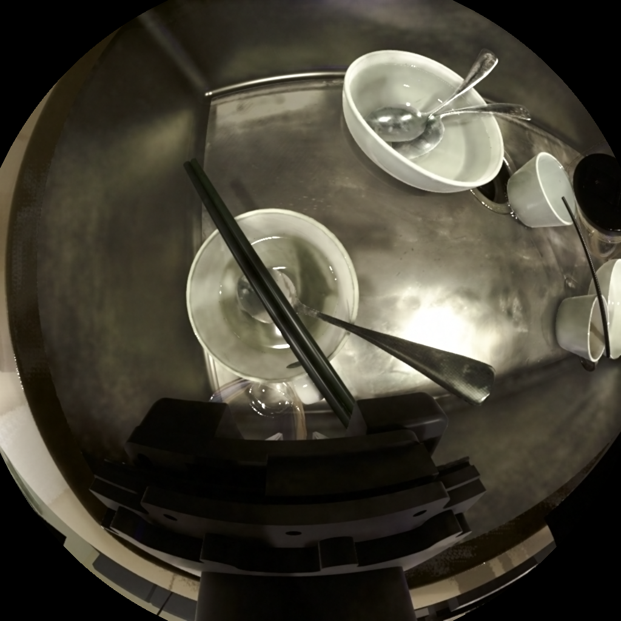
For the metal utensil near (463, 379) and the white cup near (573, 320), which is farther from the camera? Answer in a sentence. Answer: Between the metal utensil near (463, 379) and the white cup near (573, 320), the greater distance from the camera belongs to the white cup.
Camera distance of the metal spoon near (483, 107), in centimetres? Answer in a sentence. Answer: The depth of the metal spoon near (483, 107) is 12.6 cm.
Estimate the distance between the camera and the white bowl near (403, 131). (in centimetres) Answer in a sentence. Answer: Along the camera's viewing axis, the white bowl near (403, 131) is 14.9 cm out.
Please estimate how far the metal utensil near (463, 379) lies from the spot at (74, 284). (in centimetres) Answer in a sentence. Answer: The distance separating the metal utensil near (463, 379) and the spot at (74, 284) is roughly 21.1 cm.
What's the camera's distance to the chopstick near (345, 416), in centimetres? Answer in a sentence. Answer: From the lens, the chopstick near (345, 416) is about 13.9 cm away.
What distance is there between the white cup near (573, 320) and the metal spoon near (483, 107), in centimetres? Answer in a sentence. Answer: The segment joining the white cup near (573, 320) and the metal spoon near (483, 107) has a length of 27.6 cm.
Farther one, the spot at (127, 416) or the spot at (144, 378)? Answer in a sentence. Answer: Seen from the camera, of the spot at (127, 416) and the spot at (144, 378) the further one is the spot at (144, 378).
please estimate depth for the spot at (343, 99)
(in centimetres) Answer in a sentence. Answer: The range from the camera to the spot at (343, 99) is 13.9 cm.
